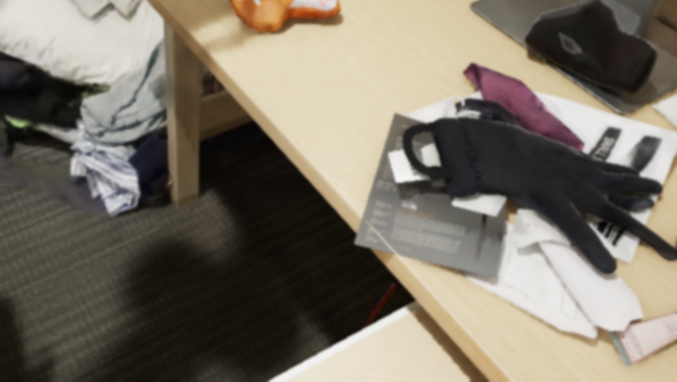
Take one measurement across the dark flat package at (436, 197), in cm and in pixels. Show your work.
True size ≈ 12.5 cm
Opposite edges: (374, 178), (504, 218)
Apparent size = √((504 - 374)² + (218 - 178)²) = 136 px
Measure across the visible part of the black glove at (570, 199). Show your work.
True size ≈ 26.5 cm
Opposite edges: (407, 128), (670, 243)
Apparent size = √((670 - 407)² + (243 - 128)²) = 287 px
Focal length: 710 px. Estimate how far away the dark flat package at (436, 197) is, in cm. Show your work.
Distance from the camera = focal length · true size / apparent size = 710 · 12.5 / 136 = 65.3 cm
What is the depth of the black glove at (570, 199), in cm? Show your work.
Distance from the camera = focal length · true size / apparent size = 710 · 26.5 / 287 = 65.6 cm
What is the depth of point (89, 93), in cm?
171.1
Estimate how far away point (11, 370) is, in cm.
133.8
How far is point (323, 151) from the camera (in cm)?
73.9
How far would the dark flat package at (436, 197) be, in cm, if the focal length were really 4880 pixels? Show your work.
Distance from the camera = focal length · true size / apparent size = 4880 · 12.5 / 136 = 448.5 cm
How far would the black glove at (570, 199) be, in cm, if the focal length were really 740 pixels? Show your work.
Distance from the camera = focal length · true size / apparent size = 740 · 26.5 / 287 = 68.3 cm
